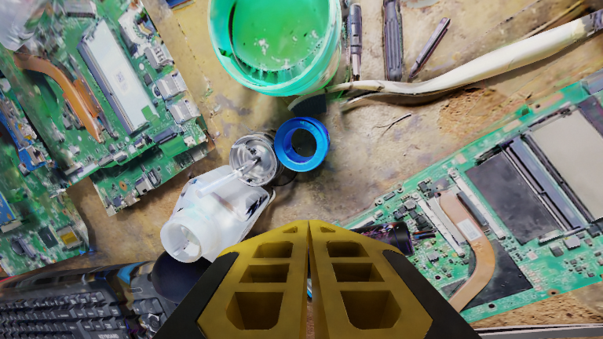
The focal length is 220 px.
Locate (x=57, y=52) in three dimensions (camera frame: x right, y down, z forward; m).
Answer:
(-0.190, -0.091, 0.174)

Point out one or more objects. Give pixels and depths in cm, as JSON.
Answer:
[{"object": "screwdriver", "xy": [396, 68], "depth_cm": 14.4}, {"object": "blue tape roll", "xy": [318, 133], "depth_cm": 15.7}, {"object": "small round container", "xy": [259, 159], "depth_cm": 17.9}]

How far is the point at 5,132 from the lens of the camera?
23.4 centimetres

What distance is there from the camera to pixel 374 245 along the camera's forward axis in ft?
0.23

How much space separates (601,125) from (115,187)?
0.38m

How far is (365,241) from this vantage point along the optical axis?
7.1 cm

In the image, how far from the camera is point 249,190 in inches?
7.24

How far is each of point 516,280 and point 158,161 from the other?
0.981 ft

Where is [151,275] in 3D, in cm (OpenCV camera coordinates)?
(-14.3, 10.2, 21.4)

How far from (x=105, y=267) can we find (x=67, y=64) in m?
0.24

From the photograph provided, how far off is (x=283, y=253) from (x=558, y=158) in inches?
6.92

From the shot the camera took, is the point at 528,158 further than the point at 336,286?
Yes

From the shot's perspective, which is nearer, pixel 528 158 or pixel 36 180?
pixel 528 158

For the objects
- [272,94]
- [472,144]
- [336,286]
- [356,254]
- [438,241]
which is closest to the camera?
[336,286]

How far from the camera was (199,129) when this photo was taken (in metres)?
0.16

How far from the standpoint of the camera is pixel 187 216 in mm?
142

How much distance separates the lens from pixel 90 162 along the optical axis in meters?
0.20

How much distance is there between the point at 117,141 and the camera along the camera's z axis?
0.19m
